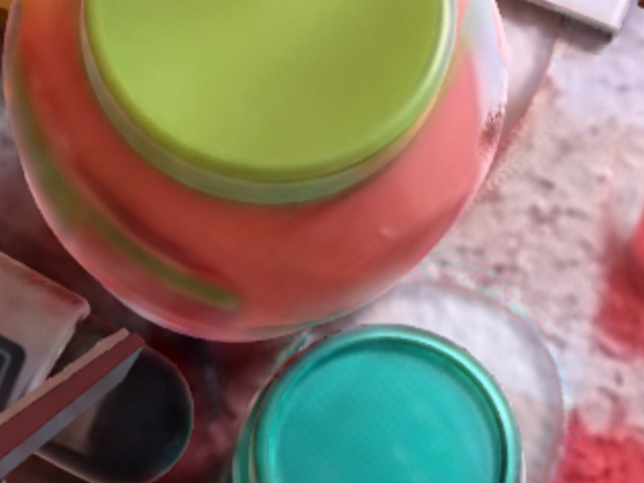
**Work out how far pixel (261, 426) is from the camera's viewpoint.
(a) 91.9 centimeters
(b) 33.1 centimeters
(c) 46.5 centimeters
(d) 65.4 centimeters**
a

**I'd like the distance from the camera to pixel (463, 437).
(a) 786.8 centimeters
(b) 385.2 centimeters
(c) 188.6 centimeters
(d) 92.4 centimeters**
d

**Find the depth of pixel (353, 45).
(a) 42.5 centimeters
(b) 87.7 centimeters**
b

